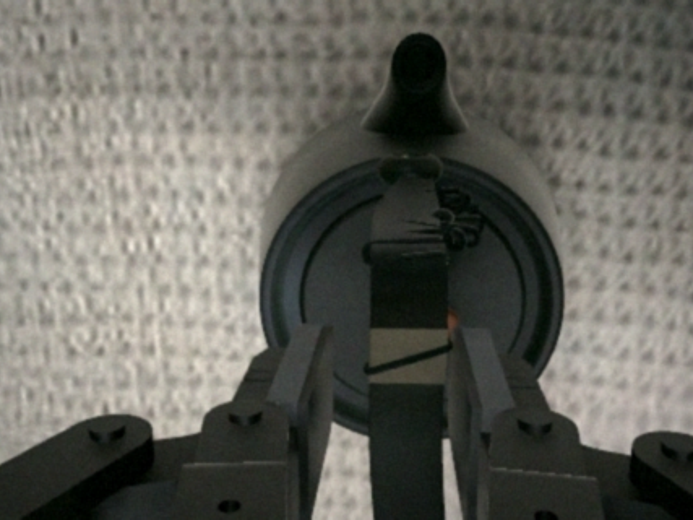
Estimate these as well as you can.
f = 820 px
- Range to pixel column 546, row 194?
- 23.9 centimetres.
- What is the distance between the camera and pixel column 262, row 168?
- 26.2 centimetres.
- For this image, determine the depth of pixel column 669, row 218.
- 25.7 centimetres.
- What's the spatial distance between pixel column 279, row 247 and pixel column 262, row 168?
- 5.8 centimetres.
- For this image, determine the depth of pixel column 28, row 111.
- 25.8 centimetres.
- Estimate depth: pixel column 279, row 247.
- 21.1 centimetres.
